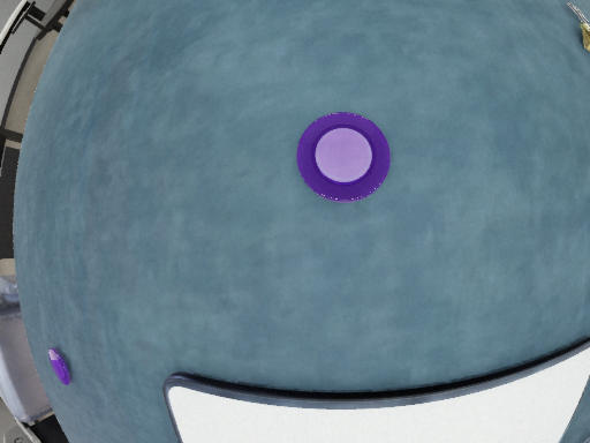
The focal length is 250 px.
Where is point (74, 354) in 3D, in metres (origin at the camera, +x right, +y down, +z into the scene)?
(-0.150, 0.091, 0.109)

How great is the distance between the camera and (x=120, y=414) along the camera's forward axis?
0.331 ft

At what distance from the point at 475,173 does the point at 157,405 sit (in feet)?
0.588

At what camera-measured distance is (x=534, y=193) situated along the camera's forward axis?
69mm

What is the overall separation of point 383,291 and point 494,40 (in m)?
0.127

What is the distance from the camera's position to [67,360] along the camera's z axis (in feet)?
0.365

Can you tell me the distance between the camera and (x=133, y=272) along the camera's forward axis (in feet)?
0.320

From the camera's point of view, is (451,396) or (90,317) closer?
(451,396)

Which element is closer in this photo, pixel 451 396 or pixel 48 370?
pixel 451 396

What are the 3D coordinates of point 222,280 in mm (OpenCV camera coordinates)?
(-26, 22, 89)

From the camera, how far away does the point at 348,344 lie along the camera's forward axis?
8.0cm

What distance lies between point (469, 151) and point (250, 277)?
0.302 ft

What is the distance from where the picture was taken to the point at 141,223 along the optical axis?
0.097 metres

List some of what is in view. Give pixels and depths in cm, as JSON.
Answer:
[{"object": "purple disc", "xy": [357, 154], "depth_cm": 7.5}]

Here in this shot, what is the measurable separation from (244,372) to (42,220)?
0.575ft

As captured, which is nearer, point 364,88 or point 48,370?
point 364,88

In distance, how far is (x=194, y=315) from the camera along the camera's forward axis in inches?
3.58

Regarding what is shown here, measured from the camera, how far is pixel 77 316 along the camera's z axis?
0.107 metres
